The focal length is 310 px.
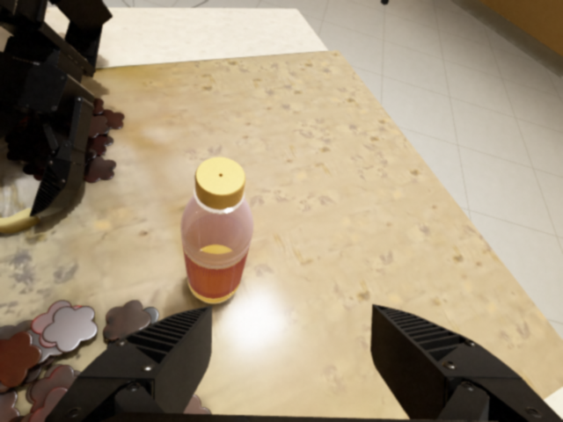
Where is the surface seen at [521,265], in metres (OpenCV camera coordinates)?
(0.927, 0.209, 1.212)

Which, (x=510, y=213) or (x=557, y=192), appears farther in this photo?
(x=557, y=192)

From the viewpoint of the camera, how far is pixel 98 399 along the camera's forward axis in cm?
7.9

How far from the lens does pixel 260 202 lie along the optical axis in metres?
0.405

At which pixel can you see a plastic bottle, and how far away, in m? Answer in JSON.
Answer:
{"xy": [222, 237], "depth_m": 0.209}

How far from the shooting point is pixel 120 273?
1.059ft

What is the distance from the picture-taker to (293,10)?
696 millimetres

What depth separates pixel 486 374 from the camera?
0.090 metres

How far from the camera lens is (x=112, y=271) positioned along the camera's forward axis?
1.058 ft

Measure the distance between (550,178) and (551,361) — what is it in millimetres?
1592

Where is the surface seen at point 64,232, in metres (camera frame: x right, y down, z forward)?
(-0.231, 0.023, 0.334)

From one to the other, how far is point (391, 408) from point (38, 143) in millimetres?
477

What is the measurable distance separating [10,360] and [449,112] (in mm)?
1929

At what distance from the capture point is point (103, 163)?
0.386 meters

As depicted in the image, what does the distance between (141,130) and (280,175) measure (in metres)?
0.200

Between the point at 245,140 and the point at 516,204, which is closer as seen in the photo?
the point at 245,140

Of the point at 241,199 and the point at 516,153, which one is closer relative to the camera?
the point at 241,199

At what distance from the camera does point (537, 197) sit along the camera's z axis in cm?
144.8

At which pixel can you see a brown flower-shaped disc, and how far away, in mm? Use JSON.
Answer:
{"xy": [112, 118], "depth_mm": 428}
